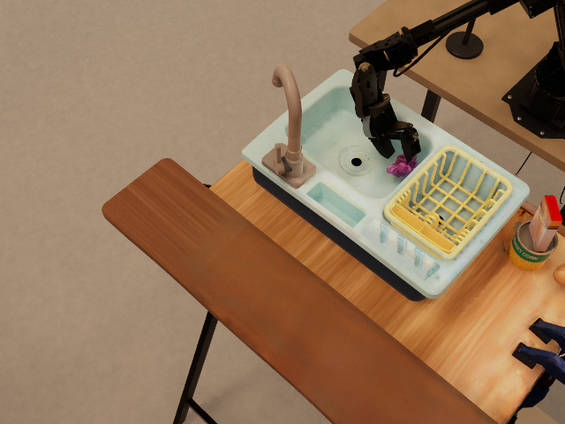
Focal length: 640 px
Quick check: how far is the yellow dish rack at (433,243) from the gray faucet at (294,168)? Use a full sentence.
The vector from the yellow dish rack at (433,243) to the gray faucet at (294,168) has a length of 23.4 cm.
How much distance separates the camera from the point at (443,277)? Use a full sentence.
From the look of it, the point at (443,277) is 90.7 cm from the camera.
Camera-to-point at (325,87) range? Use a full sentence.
The image puts the point at (325,87) at a depth of 110.7 cm.
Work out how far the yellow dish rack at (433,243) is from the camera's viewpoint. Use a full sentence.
The yellow dish rack at (433,243) has a depth from the camera of 92.9 cm.
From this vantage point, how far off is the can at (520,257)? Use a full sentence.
Relative to the camera, the can at (520,257) sits at a depth of 98.6 cm.
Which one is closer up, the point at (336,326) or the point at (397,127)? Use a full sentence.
Comparing the point at (336,326) with the point at (397,127), the nearer to the camera is the point at (336,326).
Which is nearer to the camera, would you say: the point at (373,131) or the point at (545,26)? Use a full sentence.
Of the point at (373,131) and the point at (545,26), nearest the camera position is the point at (373,131).
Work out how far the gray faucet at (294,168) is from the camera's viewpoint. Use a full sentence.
The range from the camera to the gray faucet at (294,168) is 96.8 cm.
